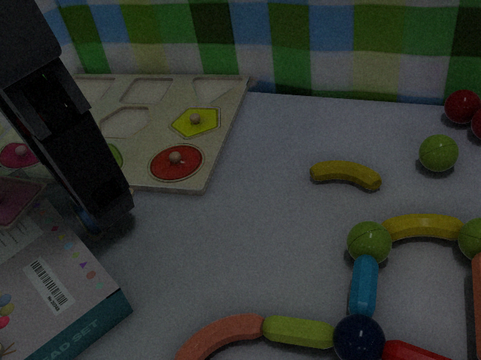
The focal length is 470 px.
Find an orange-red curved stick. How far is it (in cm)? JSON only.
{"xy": [207, 334], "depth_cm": 33.9}
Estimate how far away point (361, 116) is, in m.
0.53
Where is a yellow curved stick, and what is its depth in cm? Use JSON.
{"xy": [373, 182], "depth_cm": 43.2}
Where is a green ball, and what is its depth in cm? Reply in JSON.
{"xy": [443, 146], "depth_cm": 42.5}
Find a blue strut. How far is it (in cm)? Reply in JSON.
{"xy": [364, 262], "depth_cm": 35.1}
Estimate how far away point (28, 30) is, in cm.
27.5
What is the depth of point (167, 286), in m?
0.40
